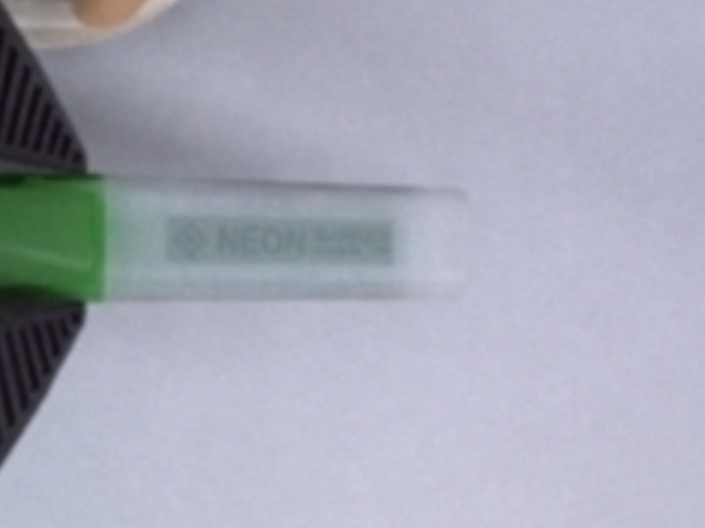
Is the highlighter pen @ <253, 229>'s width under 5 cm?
Yes
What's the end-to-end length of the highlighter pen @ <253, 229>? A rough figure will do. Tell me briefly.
I'd put the highlighter pen @ <253, 229> at 7 cm.
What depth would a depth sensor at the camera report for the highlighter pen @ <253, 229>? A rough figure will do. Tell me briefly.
21 cm.
